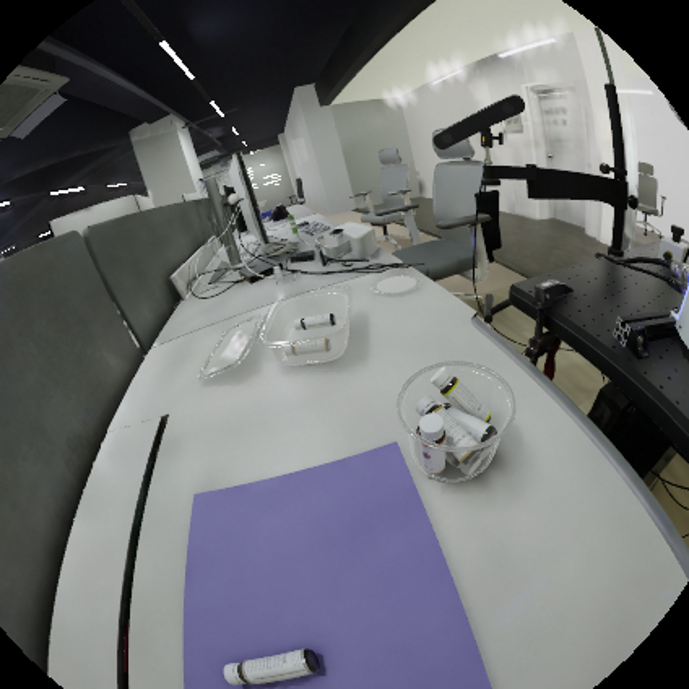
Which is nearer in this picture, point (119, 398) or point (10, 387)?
point (10, 387)

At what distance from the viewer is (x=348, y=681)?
11.6cm

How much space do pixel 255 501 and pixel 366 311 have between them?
0.421 meters

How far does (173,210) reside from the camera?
3.889 feet

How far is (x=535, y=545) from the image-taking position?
0.180 m

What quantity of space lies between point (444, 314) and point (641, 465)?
17.64 inches

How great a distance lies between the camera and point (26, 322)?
0.300 meters

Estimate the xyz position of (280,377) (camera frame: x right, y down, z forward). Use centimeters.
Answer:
(-10.5, 5.4, 47.0)

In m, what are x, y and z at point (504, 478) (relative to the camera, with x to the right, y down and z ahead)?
(0.165, 0.134, 0.247)

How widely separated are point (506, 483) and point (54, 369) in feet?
2.374

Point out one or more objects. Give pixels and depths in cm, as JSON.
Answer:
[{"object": "purple mat", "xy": [329, 546], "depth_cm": 22.8}, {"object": "clear container", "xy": [338, 303], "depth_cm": 57.0}, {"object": "white bottle", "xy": [294, 668], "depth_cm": 11.8}, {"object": "white box", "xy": [355, 239], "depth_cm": 84.7}]

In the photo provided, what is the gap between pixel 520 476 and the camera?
24.2 cm

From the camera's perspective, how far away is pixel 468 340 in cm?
44.6

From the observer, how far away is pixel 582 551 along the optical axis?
0.506 ft

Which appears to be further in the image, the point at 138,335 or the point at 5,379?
the point at 138,335

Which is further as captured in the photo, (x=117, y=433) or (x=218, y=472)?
(x=117, y=433)

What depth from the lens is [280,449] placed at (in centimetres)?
34.5

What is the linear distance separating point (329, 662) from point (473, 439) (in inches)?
9.34
